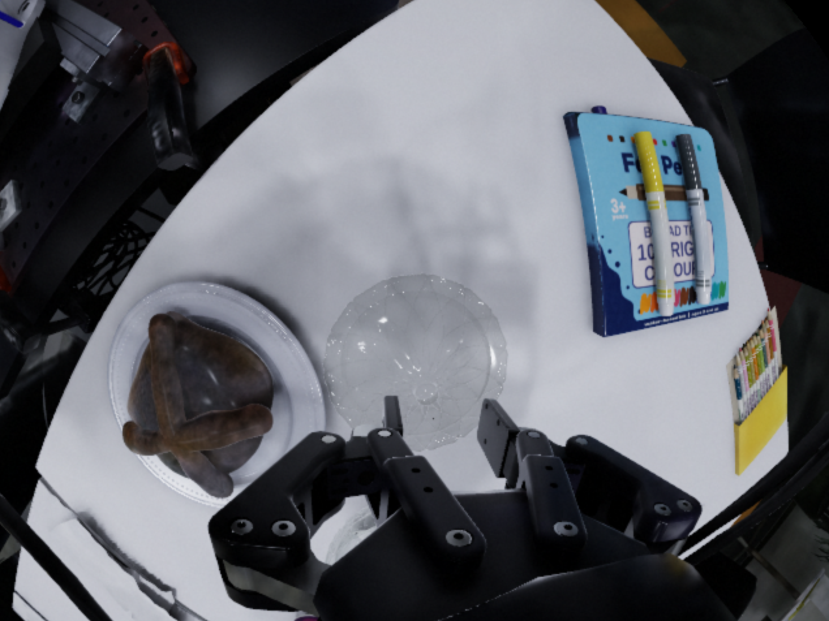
Determine the axial distance between the fingertips and the yellow marker near column 664, row 290.
Estimated 5.4 cm.

Sideways distance, fingertips to the dark brown bread near column 210, row 391?
Probably 13.9 cm to the left.

In the wrist camera, up or down from the end effector centerline, how far is the yellow marker near column 664, row 290?
Roughly 6.1 cm up.

